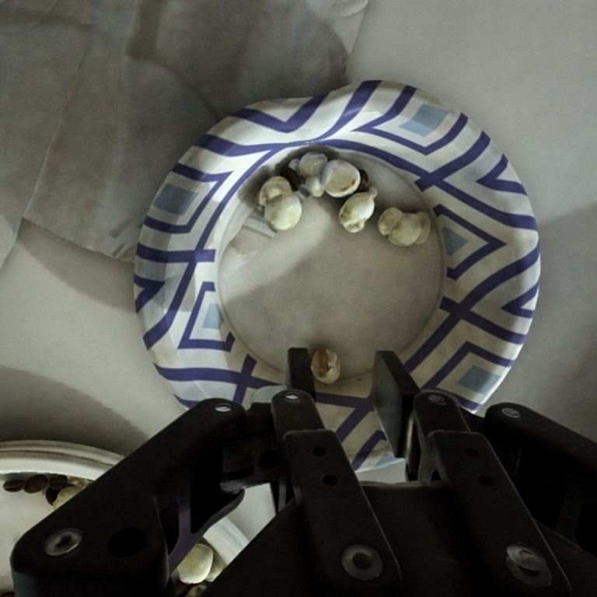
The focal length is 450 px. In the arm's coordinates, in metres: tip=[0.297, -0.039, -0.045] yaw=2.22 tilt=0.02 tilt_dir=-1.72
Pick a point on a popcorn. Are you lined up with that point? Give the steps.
Popcorn: pixel (329, 371)
Where the gripper would land: (326, 338)
Offset right in the image ≈ 0.001 m
Offset up in the image ≈ -0.011 m
Image right, in the arm's axes = (cos(yaw), sin(yaw)) = (cos(2.22), sin(2.22)) = (-0.605, 0.797)
Image up, in the arm's axes = (-sin(yaw), cos(yaw)) = (-0.797, -0.605)
Move = offset right * image right + offset up * image up = 0.001 * (-0.605, 0.797) + (-0.011) * (-0.797, -0.605) = (0.008, 0.007) m
Target = tip + move = (0.297, -0.039) + (0.008, 0.007) = (0.305, -0.032) m
Distance to move = sqrt(0.008^2 + 0.007^2) = 0.011 m
Lined up (within 0.02 m)? 0.011 < 0.02, so yes
